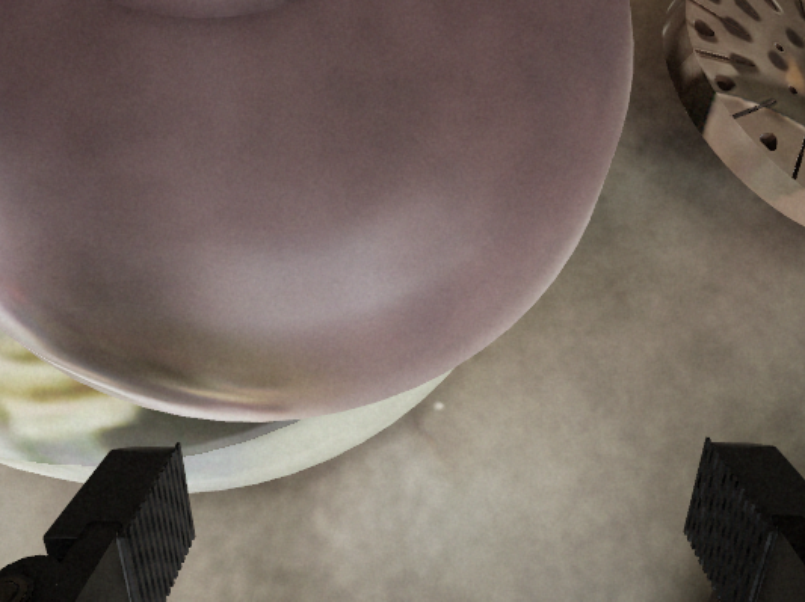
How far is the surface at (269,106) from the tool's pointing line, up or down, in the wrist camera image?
Approximately 4.8 cm up.

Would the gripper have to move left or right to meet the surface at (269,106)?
left

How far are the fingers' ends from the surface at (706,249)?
roughly 22.4 cm

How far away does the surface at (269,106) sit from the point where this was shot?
Close to 10.3 cm.

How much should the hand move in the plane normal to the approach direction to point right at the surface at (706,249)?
It's 12.0 cm right and 2.9 cm down.

